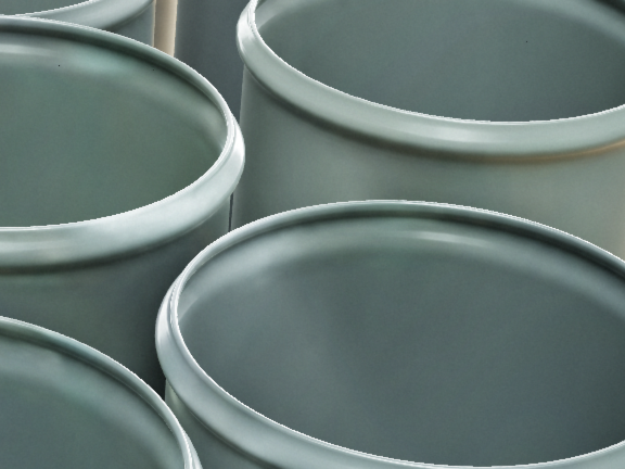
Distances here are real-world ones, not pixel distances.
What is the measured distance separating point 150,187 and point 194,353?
63mm

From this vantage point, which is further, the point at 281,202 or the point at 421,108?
the point at 421,108

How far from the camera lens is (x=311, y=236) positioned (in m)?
0.461

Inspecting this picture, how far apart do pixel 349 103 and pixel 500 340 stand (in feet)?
0.179

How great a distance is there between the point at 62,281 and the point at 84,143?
0.260 ft

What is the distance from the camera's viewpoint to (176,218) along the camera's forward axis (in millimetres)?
437

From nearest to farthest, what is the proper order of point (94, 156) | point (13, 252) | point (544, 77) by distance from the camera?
point (13, 252) → point (94, 156) → point (544, 77)

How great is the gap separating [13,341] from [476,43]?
19.3cm

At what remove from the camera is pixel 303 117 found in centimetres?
50.1

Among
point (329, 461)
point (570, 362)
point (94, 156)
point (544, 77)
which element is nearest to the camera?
point (329, 461)

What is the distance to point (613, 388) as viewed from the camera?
458 millimetres

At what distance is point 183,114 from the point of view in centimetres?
48.7

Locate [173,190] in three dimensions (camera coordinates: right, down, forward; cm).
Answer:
(-2.6, -0.8, 49.6)

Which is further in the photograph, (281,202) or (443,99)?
(443,99)

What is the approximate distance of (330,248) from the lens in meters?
0.462

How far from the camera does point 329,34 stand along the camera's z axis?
0.561 metres

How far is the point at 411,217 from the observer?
465mm

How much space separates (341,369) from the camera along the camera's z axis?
18.73 inches

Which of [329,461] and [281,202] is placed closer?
[329,461]

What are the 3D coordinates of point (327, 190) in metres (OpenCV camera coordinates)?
(0.003, -0.008, 0.503)

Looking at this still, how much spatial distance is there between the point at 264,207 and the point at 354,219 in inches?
2.28

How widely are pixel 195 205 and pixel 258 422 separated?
5.7cm

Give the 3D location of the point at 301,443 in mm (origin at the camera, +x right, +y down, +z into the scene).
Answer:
(-2, 31, 393)
